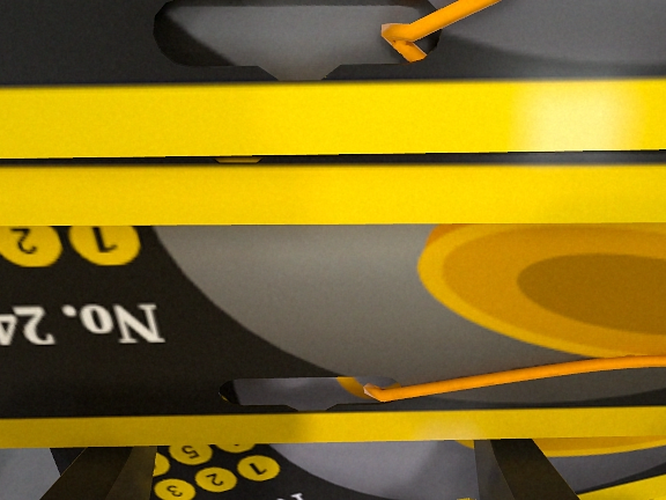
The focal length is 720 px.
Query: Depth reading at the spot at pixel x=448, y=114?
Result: 7.1 centimetres
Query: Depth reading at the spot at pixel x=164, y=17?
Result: 6.9 centimetres
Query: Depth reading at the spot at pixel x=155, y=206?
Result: 8.1 centimetres
